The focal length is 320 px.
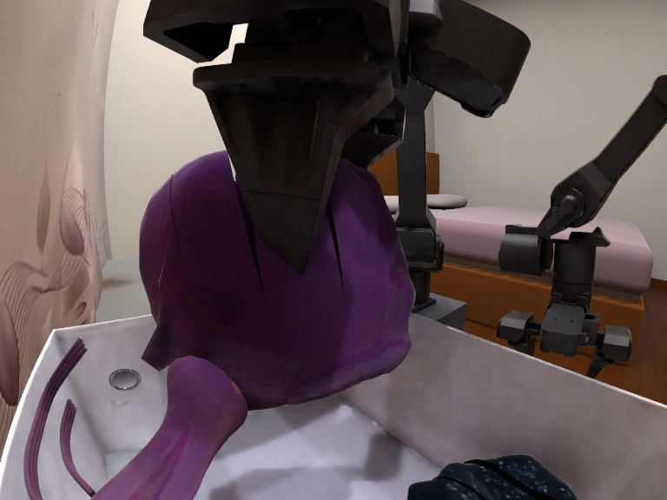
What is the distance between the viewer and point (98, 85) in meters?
0.79

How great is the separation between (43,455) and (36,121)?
31.3 cm

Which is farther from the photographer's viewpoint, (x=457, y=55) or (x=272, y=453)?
(x=272, y=453)

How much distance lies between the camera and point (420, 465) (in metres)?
0.19

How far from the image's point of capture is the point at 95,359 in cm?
16.7

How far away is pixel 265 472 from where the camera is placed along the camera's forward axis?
188mm

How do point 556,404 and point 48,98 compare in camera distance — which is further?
point 48,98

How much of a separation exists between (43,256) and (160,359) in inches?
11.37

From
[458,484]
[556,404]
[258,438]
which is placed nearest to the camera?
[458,484]

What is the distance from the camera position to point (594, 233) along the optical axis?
290 millimetres

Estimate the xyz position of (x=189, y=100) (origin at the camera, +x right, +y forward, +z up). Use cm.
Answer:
(-85.0, 162.5, 88.5)

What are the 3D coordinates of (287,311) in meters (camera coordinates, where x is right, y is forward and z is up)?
(-0.017, 0.115, -0.022)

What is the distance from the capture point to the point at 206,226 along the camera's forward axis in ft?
0.37

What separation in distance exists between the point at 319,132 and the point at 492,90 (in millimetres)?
80

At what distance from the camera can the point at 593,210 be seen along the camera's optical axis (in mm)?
273

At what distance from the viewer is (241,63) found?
0.245 ft

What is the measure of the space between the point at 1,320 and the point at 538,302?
1.58m
